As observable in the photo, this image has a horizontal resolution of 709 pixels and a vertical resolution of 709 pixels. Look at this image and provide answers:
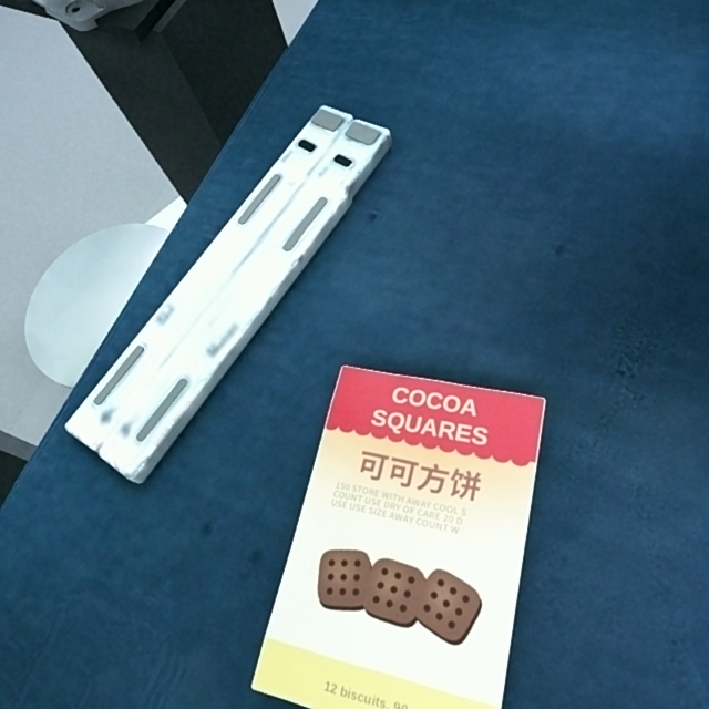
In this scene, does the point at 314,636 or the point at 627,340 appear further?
the point at 627,340

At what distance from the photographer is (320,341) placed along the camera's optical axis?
1.253 ft

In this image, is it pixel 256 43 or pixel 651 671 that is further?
pixel 256 43

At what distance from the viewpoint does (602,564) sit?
302 mm

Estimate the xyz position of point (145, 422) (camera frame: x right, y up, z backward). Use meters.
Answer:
(-0.120, -0.039, -0.364)

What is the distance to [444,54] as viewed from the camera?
1.504ft

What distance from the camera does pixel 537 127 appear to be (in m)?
0.41

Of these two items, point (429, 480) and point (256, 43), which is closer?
point (429, 480)

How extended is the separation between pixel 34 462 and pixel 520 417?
289mm

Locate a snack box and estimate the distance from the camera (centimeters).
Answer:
[432,485], 28.4 centimeters

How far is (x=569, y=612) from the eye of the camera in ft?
0.97

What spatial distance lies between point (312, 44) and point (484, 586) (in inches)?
16.28

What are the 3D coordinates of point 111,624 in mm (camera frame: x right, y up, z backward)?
(-129, -143, -337)

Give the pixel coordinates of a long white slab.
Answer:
(191, 352)

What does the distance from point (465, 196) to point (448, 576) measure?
23.9cm

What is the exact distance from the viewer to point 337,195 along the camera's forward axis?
40.5 cm

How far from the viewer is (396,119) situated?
1.452 feet

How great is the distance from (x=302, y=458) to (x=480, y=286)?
0.472 feet

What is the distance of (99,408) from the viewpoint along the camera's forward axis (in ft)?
1.23
